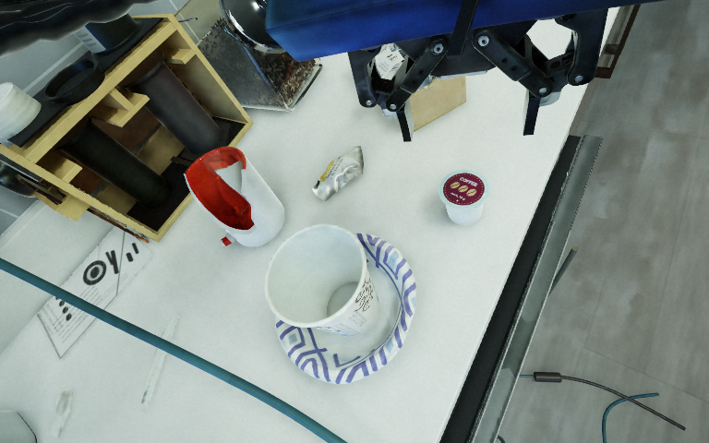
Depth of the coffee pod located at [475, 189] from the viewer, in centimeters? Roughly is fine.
33 centimeters

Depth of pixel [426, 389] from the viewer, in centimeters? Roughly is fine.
30 centimeters

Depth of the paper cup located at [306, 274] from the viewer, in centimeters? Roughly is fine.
32 centimeters

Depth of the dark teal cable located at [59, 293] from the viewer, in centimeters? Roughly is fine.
30 centimeters

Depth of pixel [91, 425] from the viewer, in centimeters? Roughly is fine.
38 centimeters

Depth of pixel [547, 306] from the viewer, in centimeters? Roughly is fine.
107 centimeters

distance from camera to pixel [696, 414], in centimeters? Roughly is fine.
84 centimeters

